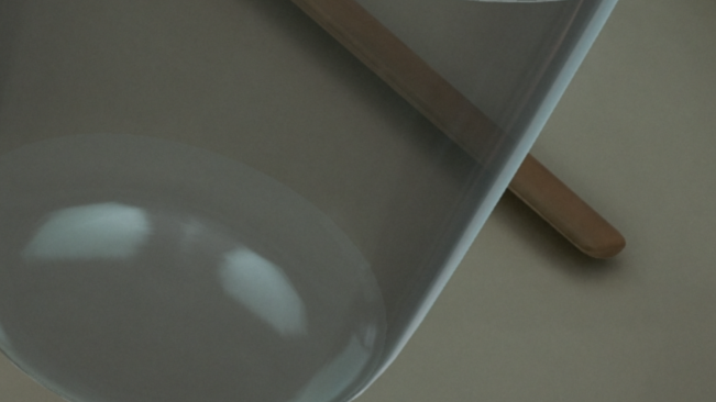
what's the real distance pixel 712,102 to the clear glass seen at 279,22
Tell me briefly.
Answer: 17.5 centimetres or so.
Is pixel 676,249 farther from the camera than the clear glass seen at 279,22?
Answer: Yes
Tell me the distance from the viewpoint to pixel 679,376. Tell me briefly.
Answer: That's 24.1 centimetres.
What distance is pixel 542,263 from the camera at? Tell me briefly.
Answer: Maybe 25.3 centimetres.
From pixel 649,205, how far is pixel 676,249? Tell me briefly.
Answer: Roughly 1.1 centimetres in a straight line.
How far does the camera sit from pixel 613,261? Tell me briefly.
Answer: Its depth is about 25.9 centimetres.
